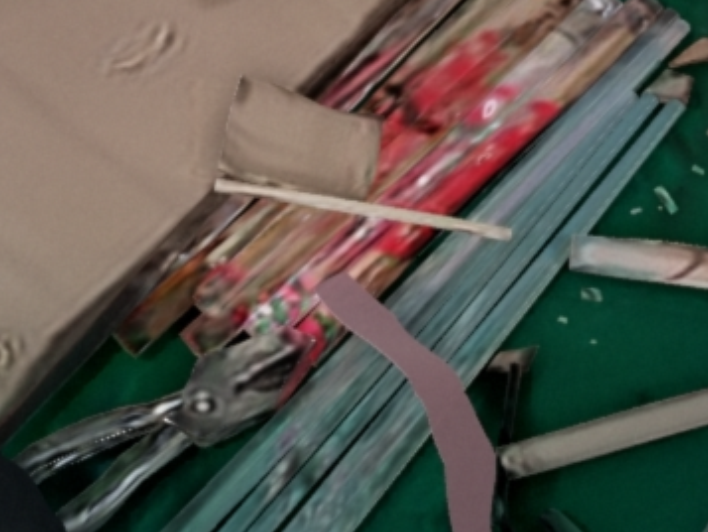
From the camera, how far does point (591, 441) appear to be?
62.3cm

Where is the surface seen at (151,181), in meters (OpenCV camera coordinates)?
(-0.081, -0.034, 0.659)

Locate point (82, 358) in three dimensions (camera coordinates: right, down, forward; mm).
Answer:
(-106, 36, 642)

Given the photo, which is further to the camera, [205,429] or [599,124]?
[599,124]

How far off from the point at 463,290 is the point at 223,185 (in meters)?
0.10

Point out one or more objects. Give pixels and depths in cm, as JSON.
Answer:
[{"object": "translucent glue stick", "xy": [264, 521], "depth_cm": 62.0}]

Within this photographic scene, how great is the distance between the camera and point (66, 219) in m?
0.65

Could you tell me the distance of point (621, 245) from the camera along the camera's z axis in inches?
25.77

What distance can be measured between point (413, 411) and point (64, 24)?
220mm

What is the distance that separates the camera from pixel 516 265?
0.66m

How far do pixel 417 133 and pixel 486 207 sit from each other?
4.3 cm

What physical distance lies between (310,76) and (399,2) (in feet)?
0.18

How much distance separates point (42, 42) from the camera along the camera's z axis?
687 mm

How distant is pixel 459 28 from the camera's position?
69.5 cm

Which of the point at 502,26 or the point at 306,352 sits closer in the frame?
the point at 306,352

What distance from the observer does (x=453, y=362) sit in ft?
2.11

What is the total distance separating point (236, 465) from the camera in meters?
0.63
